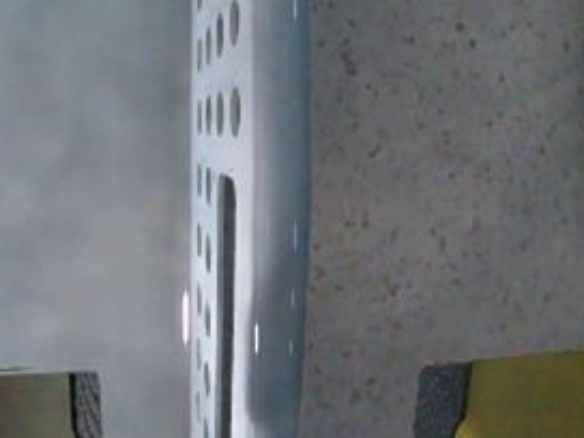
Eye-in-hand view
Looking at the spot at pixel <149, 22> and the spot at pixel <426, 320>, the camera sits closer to the spot at pixel <149, 22>.
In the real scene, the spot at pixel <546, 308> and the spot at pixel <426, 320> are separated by 5 cm, point to point.
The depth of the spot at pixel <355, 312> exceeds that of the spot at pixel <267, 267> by 10 cm.
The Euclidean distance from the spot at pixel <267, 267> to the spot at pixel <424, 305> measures 11 cm.
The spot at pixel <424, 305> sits 18 cm from the camera.
